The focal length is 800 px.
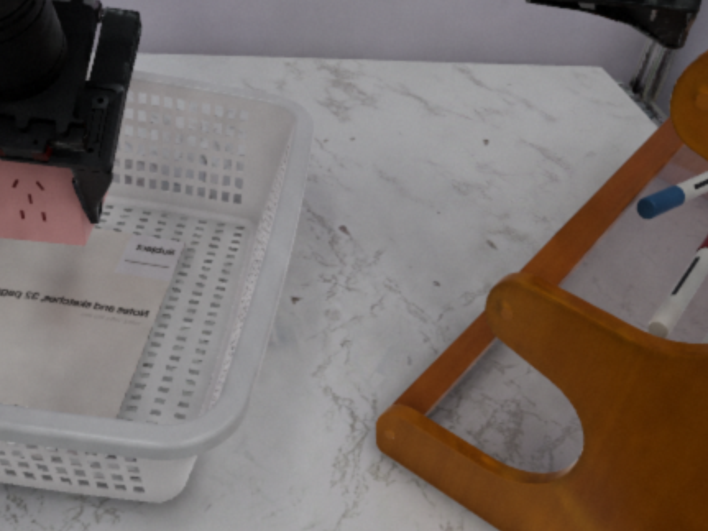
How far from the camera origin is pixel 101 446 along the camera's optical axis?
366mm

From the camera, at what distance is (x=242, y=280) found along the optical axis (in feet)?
2.02

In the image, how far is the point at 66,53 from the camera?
41.4cm

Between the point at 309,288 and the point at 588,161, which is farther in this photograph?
the point at 588,161

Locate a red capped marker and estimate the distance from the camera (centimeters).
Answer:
(685, 291), 41.1 centimeters

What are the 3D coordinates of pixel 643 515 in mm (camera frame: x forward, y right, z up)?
(404, 147, -127)

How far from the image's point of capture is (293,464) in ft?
1.62

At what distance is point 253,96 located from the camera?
0.63m

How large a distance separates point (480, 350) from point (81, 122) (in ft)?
0.99

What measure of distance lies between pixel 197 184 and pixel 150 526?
30.3 cm

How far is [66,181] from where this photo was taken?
459 millimetres

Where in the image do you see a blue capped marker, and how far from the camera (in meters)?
[690, 193], 0.490 meters

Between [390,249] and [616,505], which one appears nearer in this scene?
[616,505]

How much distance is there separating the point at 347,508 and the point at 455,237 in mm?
298

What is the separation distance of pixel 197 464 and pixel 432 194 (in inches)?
14.39

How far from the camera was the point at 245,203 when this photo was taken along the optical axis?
0.66m

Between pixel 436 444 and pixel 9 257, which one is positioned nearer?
pixel 436 444

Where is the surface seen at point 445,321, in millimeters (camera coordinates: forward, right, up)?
(617, 71, -43)

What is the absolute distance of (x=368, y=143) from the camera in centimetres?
80.3
